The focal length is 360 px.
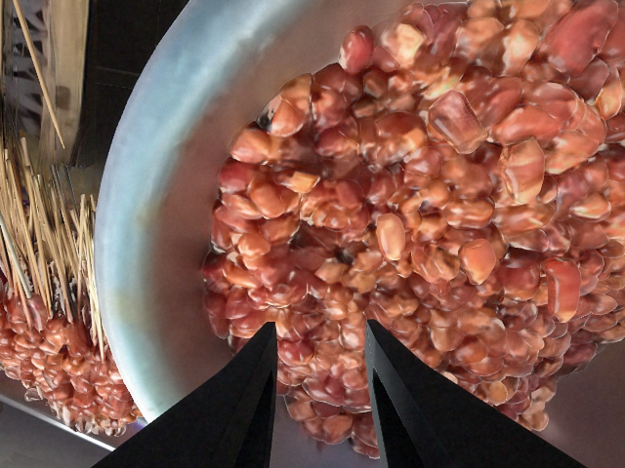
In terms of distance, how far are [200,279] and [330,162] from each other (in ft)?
0.427

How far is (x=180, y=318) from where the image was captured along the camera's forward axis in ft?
0.816

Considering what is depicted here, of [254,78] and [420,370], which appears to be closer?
[420,370]

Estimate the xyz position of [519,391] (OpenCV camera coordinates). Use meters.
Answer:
(0.184, 0.140, 0.316)

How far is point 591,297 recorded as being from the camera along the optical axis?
26.7 cm

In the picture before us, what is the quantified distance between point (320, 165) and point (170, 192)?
0.309ft

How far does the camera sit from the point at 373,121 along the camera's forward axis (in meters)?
0.234

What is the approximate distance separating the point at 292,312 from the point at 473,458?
221 mm

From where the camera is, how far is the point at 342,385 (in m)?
0.281

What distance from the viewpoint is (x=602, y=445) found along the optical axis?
1.005ft

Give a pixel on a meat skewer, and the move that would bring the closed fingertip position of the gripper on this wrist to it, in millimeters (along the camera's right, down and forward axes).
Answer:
(34, 304), offset (-262, 33, 217)

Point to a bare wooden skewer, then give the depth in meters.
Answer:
(31, 51), 0.224 meters

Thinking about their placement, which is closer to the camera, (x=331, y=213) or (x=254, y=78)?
(x=254, y=78)

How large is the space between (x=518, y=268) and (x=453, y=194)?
0.232ft

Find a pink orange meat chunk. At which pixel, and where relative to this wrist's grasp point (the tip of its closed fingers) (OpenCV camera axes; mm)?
(526, 179), offset (121, -64, 90)

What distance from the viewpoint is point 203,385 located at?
0.070 metres

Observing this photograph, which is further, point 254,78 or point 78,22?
point 78,22

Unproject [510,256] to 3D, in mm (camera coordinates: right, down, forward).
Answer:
(135, 16, 243)

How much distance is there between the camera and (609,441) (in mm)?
304

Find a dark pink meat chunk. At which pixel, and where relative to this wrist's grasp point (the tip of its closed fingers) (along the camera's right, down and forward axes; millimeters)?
[457,111], offset (76, -100, 79)

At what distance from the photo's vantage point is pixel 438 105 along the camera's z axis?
0.195 meters
